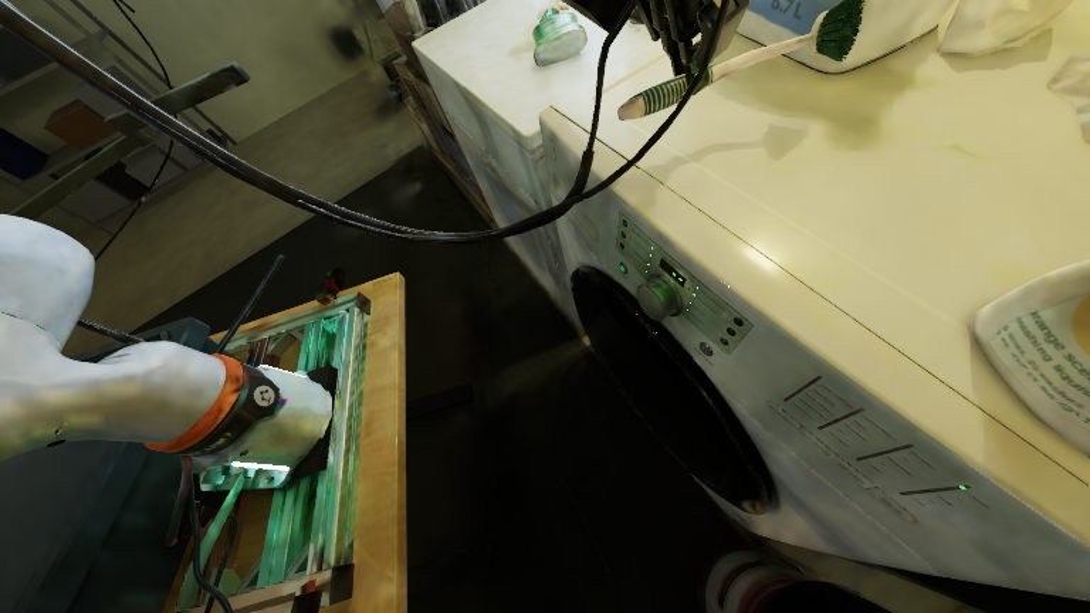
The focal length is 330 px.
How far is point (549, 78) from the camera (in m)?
0.74
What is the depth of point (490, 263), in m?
1.72
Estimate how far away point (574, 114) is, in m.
0.50
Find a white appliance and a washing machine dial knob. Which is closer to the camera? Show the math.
White appliance: pixel (524, 202), depth: about 93.7 cm
Washing machine dial knob: pixel (656, 295), depth: about 38.6 cm
Compare the depths: 38.6 < 93.7
Closer: washing machine dial knob
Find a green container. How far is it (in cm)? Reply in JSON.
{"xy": [552, 29], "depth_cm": 75.6}
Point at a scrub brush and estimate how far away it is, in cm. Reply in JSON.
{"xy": [846, 16], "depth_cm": 31.3}
